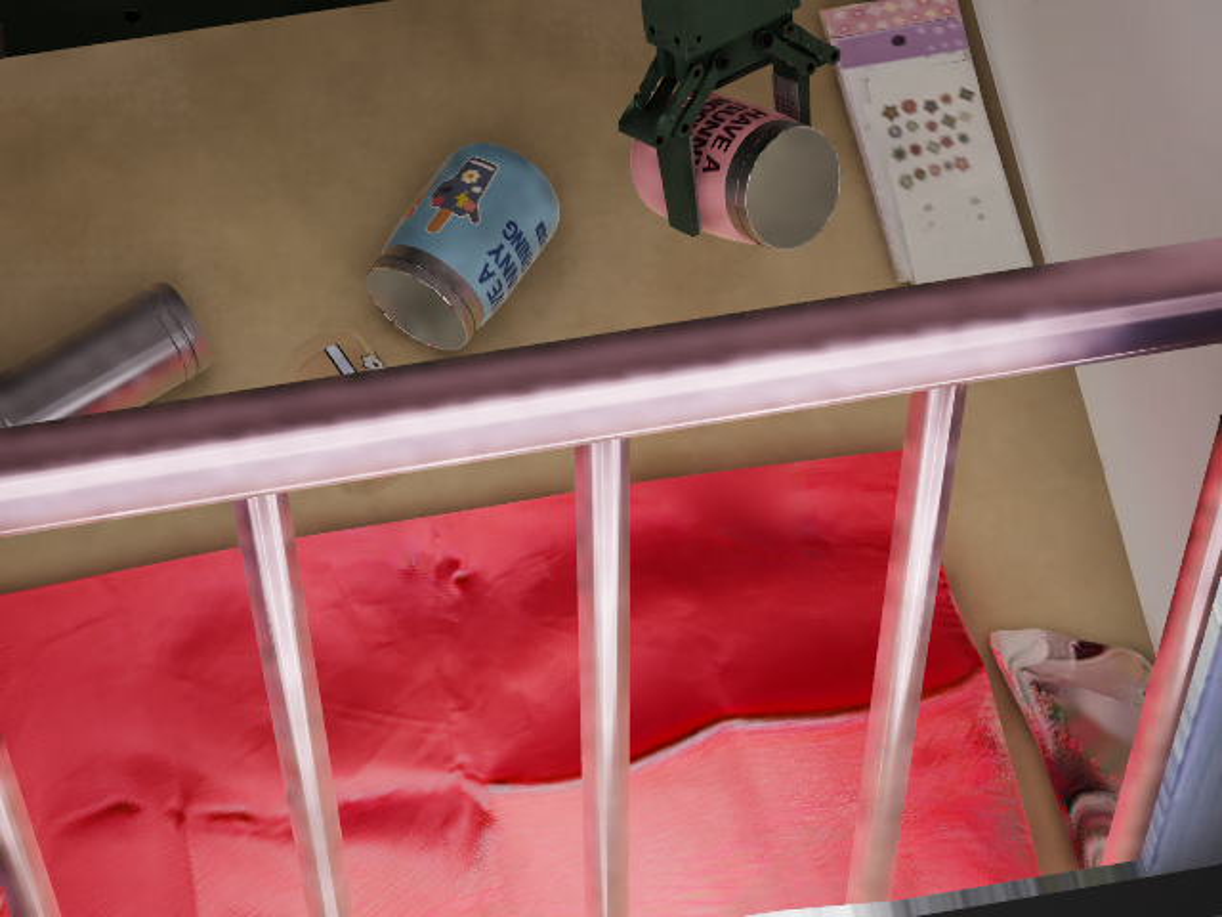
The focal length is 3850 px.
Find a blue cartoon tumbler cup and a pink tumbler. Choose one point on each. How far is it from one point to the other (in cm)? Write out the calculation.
Blue cartoon tumbler cup: at (476, 201), depth ≈ 244.2 cm
Pink tumbler: at (778, 172), depth ≈ 240.5 cm
Gap across the image ≈ 19.0 cm
Depth gap = 244.2 − 240.5 = 3.7 cm
Straight-line distance = √(gap across the image² + depth gap²) = √(19.0² + 3.7²) = 19.4 cm
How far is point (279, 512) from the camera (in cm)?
146.4
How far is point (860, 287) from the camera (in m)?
2.508
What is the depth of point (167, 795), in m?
2.305
